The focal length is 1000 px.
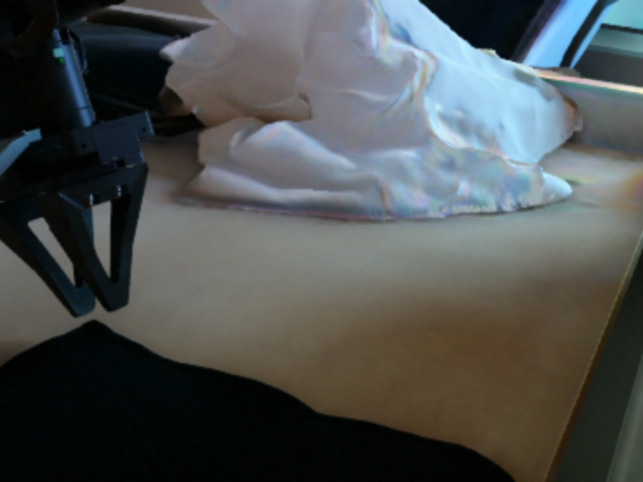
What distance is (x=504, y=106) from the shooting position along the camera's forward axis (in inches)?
37.99

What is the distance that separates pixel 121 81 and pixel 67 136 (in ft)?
1.76

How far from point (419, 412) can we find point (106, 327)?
18.6 cm

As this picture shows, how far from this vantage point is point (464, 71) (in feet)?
3.07

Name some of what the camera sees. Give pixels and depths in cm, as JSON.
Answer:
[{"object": "crumpled white bag", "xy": [329, 149], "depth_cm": 84.1}]

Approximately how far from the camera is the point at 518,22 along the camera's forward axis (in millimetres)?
1374

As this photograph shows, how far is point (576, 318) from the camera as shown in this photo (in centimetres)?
65.8

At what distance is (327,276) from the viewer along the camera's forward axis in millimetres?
689

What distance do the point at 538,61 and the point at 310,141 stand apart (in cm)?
62.0

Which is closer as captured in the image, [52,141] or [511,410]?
[52,141]

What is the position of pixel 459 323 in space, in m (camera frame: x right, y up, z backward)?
(0.088, -0.053, -0.636)

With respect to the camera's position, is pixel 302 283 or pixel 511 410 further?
pixel 302 283

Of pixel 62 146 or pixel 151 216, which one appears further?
pixel 151 216

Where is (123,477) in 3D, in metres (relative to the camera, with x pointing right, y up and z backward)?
(-0.090, -0.107, -0.449)

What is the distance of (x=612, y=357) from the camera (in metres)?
1.14

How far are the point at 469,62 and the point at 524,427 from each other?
53.6cm

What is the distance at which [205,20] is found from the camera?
3.980 feet

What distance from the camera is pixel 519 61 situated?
1310 mm
